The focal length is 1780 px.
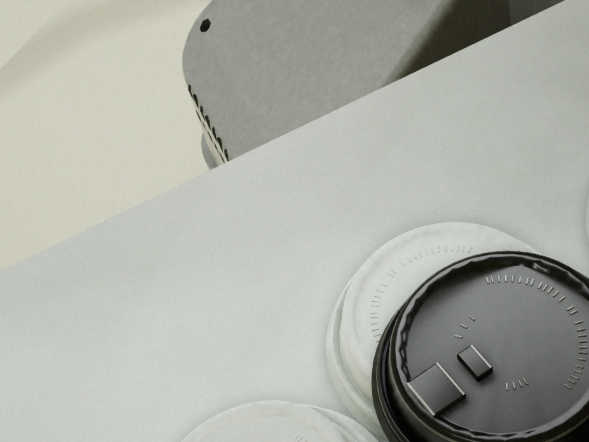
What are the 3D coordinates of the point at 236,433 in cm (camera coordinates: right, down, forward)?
(-1.8, 6.6, 55.2)

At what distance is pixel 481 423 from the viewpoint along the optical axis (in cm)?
52.6

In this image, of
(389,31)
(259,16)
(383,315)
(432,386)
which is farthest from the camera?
(259,16)

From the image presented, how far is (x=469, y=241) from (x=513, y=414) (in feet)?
0.253

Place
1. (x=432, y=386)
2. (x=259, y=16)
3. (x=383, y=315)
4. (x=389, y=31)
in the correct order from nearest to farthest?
(x=432, y=386) < (x=383, y=315) < (x=389, y=31) < (x=259, y=16)

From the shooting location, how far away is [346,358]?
57.5 centimetres

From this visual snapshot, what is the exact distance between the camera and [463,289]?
0.553m

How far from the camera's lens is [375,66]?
1.259 metres

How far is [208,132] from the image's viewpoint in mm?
1396

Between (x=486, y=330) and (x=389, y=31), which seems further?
(x=389, y=31)

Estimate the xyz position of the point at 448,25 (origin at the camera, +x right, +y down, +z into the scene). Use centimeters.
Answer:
(10.7, -13.6, 123.9)

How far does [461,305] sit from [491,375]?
0.087 feet

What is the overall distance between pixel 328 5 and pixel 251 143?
116 mm

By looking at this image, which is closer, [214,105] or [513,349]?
[513,349]

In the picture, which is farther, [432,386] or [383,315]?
[383,315]

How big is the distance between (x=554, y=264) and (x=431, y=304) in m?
0.040

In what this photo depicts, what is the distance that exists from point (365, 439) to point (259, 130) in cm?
78.3

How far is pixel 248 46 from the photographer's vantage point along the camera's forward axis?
4.407ft

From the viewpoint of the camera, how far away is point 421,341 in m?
0.545

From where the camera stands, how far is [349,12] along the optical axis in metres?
1.286

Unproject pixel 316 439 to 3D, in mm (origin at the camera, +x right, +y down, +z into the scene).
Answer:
(7, 66, 539)

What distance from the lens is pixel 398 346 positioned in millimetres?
545

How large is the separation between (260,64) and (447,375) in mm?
816
